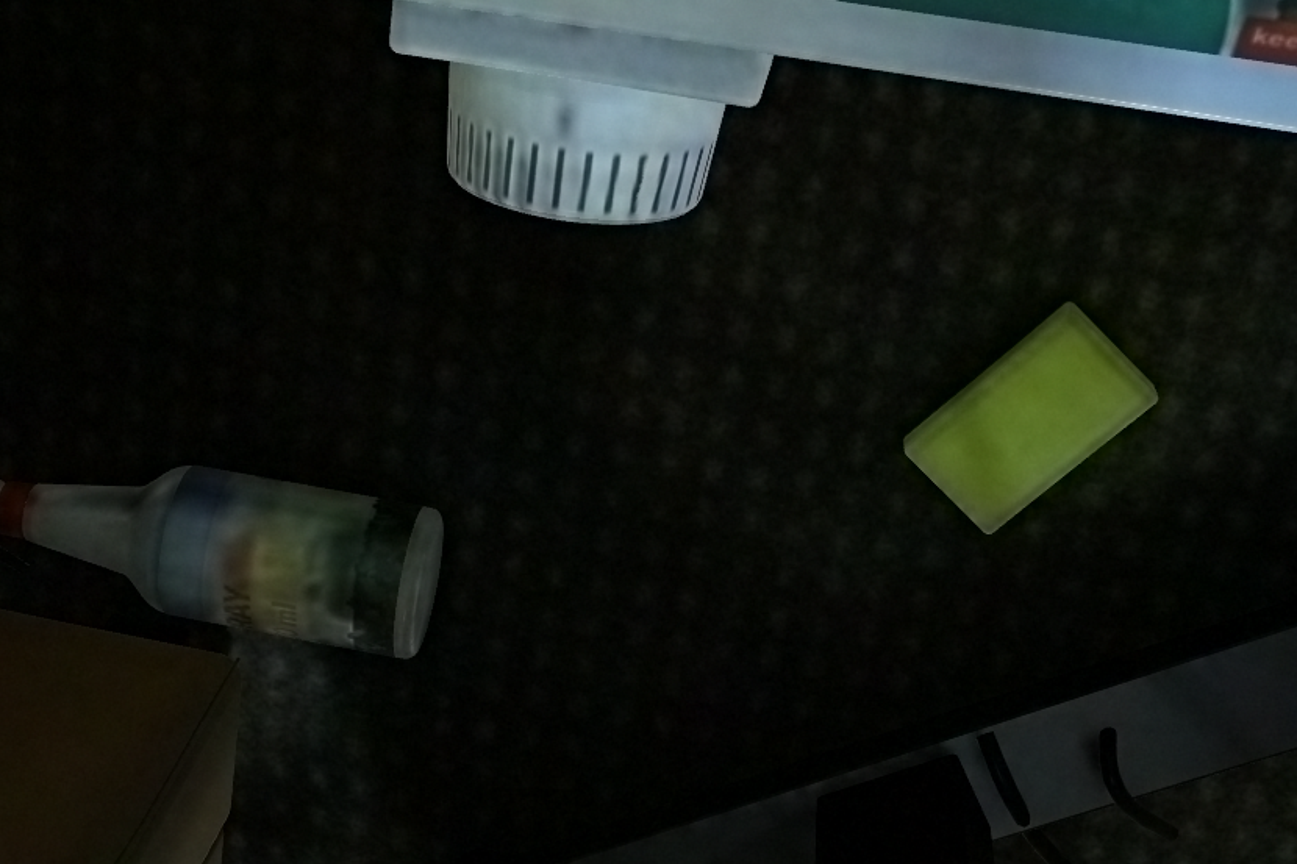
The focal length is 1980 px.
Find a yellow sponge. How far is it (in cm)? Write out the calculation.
Pixel: (988, 438)
Endpoints: (942, 491), (1117, 346)
Apparent size = √((1117 - 942)² + (491 - 346)²) = 227 px
Actual size ≈ 11.5 cm
Distance = focal length · actual size / apparent size = 1980 · 11.5 / 227 = 100.3 cm
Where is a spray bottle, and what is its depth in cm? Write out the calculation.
Pixel: (322, 581)
Endpoints: (156, 609), (183, 465)
Apparent size = √((183 - 156)² + (609 - 465)²) = 147 px
Actual size ≈ 8.1 cm
Distance = focal length · actual size / apparent size = 1980 · 8.1 / 147 = 109.1 cm
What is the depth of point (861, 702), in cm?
112.7
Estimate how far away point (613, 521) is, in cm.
111.1
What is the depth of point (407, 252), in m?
1.07
